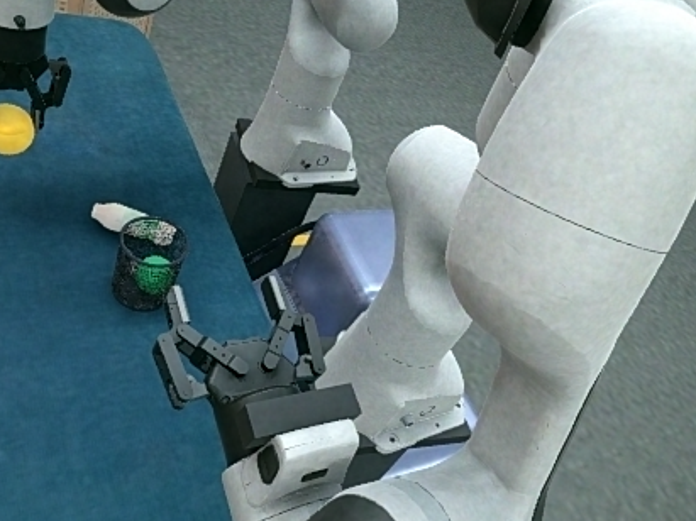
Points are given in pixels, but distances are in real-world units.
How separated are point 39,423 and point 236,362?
1.084 ft

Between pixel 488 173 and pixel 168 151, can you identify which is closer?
pixel 488 173

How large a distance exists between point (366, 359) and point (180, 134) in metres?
0.588

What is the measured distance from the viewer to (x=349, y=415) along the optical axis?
514 mm

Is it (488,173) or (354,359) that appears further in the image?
(354,359)

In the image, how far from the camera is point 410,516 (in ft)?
1.412

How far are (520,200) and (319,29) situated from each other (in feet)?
2.654

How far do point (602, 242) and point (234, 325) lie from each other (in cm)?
68.4

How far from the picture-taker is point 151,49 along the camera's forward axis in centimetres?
132.9

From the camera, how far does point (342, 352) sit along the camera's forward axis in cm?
87.8

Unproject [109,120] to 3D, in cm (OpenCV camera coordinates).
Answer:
(-41.1, -24.0, 113.5)

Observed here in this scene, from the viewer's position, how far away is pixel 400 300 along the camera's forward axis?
76.5 cm

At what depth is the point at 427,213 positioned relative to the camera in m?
0.701

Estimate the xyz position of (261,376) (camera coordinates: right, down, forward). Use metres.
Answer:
(-0.073, 0.098, 0.573)

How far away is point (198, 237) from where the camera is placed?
1.033m

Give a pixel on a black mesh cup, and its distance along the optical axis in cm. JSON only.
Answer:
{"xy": [126, 291], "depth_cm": 87.4}

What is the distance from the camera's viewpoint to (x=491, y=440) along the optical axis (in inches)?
19.45

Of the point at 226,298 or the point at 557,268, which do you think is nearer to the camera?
the point at 557,268
